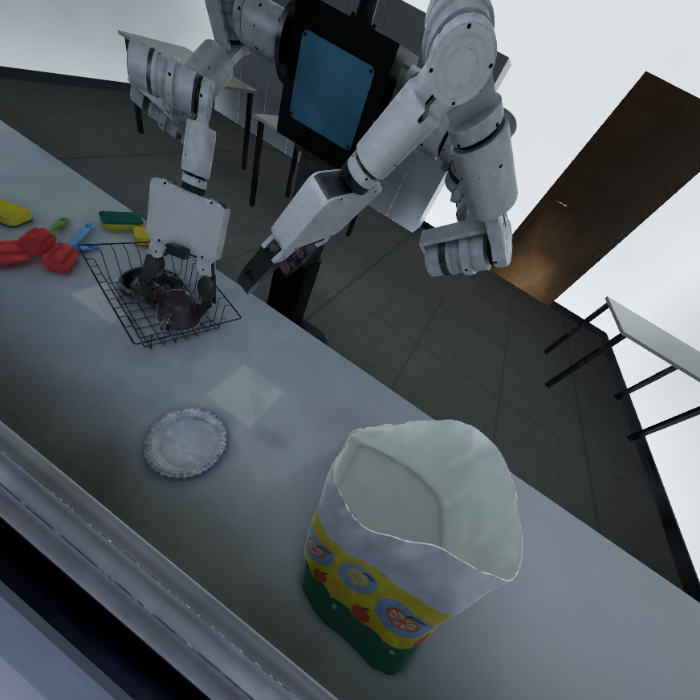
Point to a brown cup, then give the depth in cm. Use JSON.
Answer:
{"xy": [178, 305], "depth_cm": 70.1}

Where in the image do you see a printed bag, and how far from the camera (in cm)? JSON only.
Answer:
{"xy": [380, 563], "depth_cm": 38.0}

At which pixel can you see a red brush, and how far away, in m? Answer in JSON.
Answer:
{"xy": [34, 236], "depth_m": 0.715}

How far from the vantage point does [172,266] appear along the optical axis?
3.032 ft

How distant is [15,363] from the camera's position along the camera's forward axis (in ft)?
1.889

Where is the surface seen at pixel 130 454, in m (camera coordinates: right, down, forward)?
(-0.431, 0.211, 0.542)

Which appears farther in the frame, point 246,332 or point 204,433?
point 246,332

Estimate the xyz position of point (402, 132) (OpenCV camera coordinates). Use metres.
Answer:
(0.060, -0.244, 0.343)

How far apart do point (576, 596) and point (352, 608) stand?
0.616 metres

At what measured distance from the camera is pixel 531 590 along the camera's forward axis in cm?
65.1

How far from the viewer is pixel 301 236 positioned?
0.436 m

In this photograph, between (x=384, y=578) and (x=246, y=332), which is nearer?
(x=384, y=578)

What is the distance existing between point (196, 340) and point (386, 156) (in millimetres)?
652

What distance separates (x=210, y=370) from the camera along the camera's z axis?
72.8 centimetres

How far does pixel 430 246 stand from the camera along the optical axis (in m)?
0.608

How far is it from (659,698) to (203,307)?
1.358 m

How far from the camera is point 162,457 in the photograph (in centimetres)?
55.4

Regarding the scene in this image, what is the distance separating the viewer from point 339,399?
817 millimetres

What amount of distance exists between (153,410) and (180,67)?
2.138 ft

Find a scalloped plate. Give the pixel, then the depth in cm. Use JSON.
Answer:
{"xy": [197, 431], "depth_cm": 61.0}

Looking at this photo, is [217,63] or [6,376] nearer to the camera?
[6,376]
